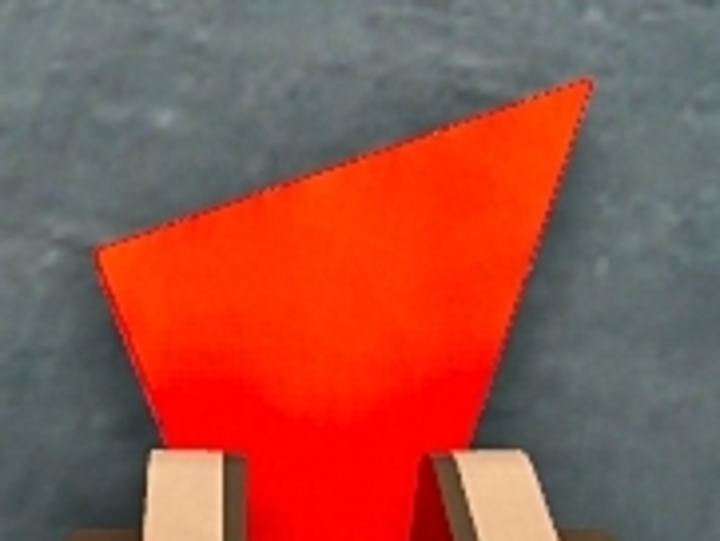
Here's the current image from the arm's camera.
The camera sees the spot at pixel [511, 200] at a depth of 11.3 cm.
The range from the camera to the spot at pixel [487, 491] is 8.6 cm.
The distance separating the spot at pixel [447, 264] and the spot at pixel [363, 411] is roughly 1.5 cm.
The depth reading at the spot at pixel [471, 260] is 11.1 cm.
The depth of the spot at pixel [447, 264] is 11.0 cm.
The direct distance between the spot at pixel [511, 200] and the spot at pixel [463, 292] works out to 1.0 cm.
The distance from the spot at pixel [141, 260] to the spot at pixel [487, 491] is 3.8 cm.
